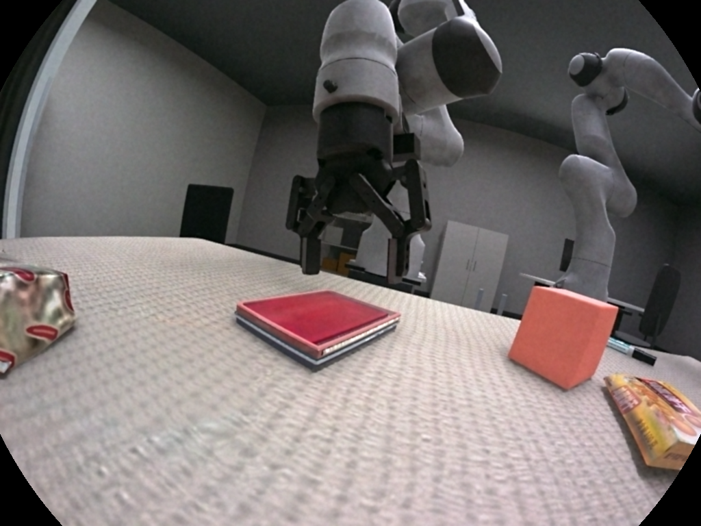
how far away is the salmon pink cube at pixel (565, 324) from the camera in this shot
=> 16.4 centimeters
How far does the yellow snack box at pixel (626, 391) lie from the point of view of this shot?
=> 10.9 centimeters
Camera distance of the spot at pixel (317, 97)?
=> 22.4 centimeters
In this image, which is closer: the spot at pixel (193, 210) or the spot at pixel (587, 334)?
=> the spot at pixel (587, 334)
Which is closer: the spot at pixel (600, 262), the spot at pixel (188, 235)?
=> the spot at pixel (600, 262)
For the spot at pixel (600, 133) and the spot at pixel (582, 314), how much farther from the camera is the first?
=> 25.4 centimeters
